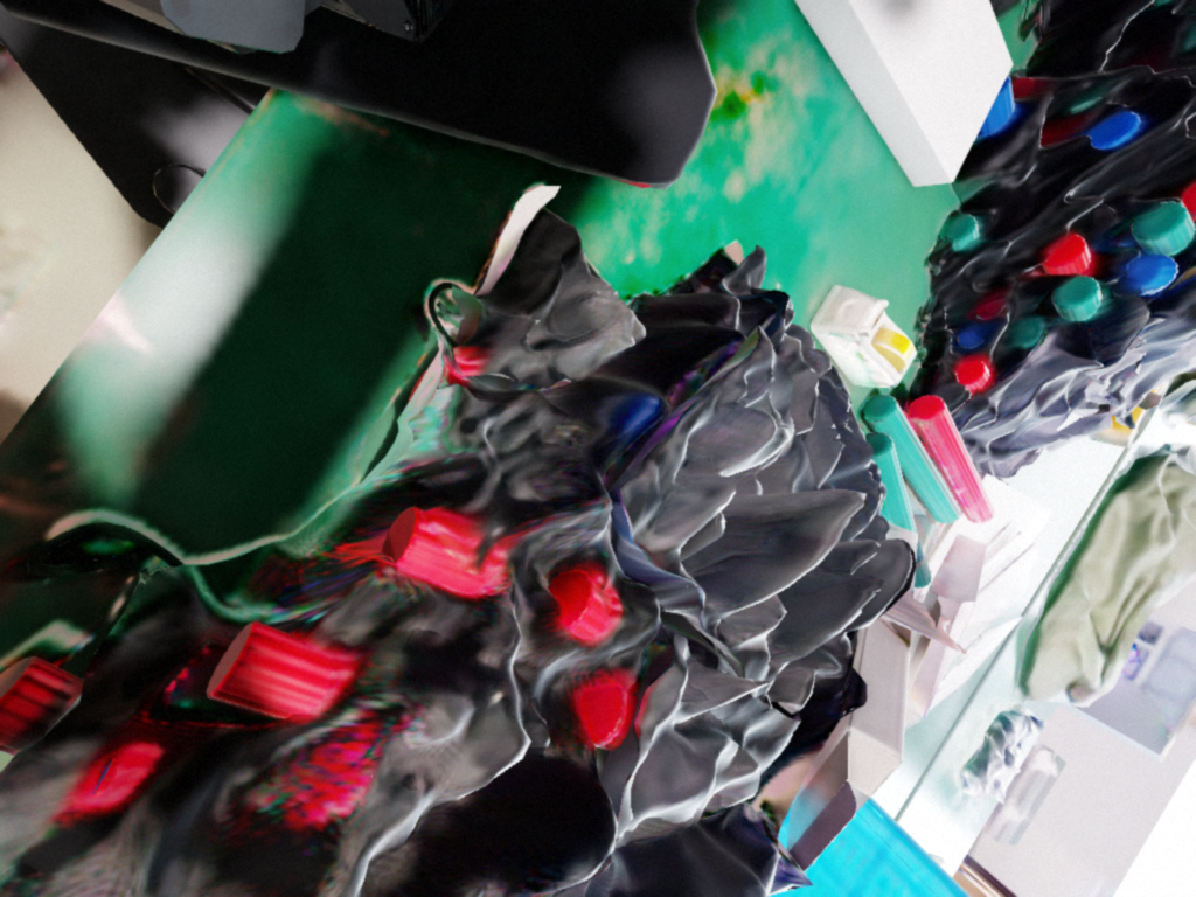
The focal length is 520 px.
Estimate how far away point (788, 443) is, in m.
0.38
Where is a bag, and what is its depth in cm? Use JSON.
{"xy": [734, 447], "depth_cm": 30.2}
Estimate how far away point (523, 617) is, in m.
0.29
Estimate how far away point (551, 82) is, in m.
0.30
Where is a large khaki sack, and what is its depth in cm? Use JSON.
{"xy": [1123, 572], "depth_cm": 134.6}
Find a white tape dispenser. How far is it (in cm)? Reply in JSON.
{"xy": [850, 338], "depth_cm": 50.6}
